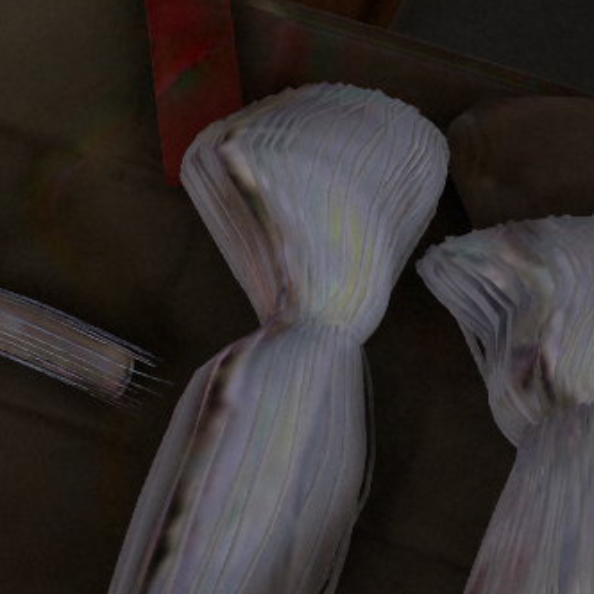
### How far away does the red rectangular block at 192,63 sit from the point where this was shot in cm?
The red rectangular block at 192,63 sits about 95.7 cm away.

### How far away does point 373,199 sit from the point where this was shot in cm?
Point 373,199 sits about 89.8 cm away.

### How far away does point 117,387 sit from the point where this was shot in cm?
Point 117,387 sits about 90.8 cm away.

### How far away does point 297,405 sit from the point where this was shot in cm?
Point 297,405 sits about 86.9 cm away.

